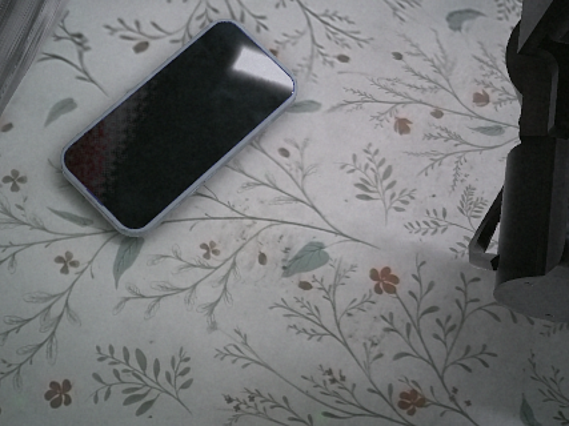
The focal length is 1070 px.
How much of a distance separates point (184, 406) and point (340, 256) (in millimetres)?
133

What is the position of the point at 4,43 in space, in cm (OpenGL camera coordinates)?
(-18.6, 11.3, -71.0)

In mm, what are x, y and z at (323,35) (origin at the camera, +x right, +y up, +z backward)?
(26, 118, -712)

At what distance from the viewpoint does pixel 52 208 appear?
25.92 inches

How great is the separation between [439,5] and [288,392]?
28.1 cm

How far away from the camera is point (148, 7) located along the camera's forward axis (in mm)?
705

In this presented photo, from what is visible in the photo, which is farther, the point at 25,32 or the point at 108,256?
the point at 25,32

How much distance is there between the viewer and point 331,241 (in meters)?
0.67

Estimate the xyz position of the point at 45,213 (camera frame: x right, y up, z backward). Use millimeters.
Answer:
(-147, 0, -657)

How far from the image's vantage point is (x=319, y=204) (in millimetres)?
676

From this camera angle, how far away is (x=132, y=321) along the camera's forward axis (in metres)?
0.64

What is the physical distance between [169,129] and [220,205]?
57 mm

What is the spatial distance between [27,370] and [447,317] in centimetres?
25.5

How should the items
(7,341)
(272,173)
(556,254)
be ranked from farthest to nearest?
(272,173) → (7,341) → (556,254)

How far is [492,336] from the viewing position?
66.2cm

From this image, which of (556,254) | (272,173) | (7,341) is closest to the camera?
(556,254)

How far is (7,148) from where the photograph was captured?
66.7cm

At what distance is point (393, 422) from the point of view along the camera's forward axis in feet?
2.10

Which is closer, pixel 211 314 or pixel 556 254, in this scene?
pixel 556 254

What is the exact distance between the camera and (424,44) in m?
0.72

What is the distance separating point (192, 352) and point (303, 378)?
6.8cm

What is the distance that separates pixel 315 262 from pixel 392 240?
2.03 inches

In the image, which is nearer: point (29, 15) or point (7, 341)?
point (7, 341)
